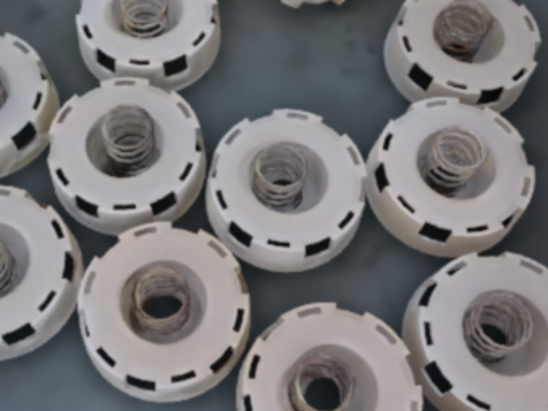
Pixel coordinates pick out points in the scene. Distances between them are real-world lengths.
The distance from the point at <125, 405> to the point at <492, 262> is fifteen centimetres.
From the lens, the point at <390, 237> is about thirty-one centimetres away.
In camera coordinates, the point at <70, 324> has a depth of twenty-eight centimetres.
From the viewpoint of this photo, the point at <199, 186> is thirty centimetres away.
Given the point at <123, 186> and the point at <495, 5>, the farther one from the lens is the point at <495, 5>.
